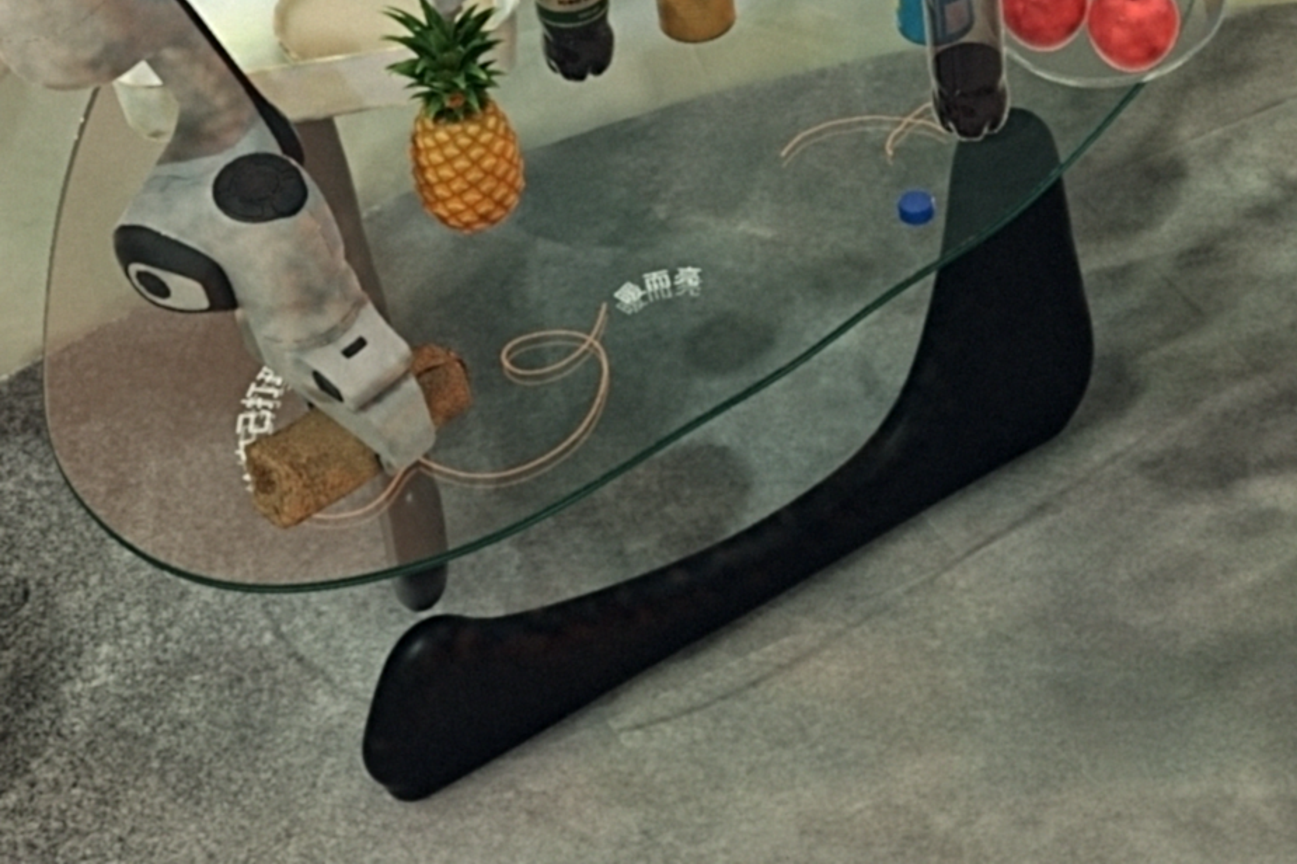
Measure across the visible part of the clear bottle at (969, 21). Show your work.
Real span: about 6.3 cm
Endpoints: (925, 25), (1002, 19)
Span in pixels = sqrt((1002 - 925)^2 + (25 - 19)^2) = 77 px
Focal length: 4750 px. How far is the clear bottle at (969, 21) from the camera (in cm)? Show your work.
Depth = focal length * real span / span in pixels = 4750 * 6.3 / 77 = 388.6 cm
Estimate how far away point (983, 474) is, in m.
4.196
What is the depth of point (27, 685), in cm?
412.3
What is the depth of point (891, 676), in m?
4.038
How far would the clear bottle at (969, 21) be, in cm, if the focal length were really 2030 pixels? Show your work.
Depth = focal length * real span / span in pixels = 2030 * 6.3 / 77 = 166.1 cm
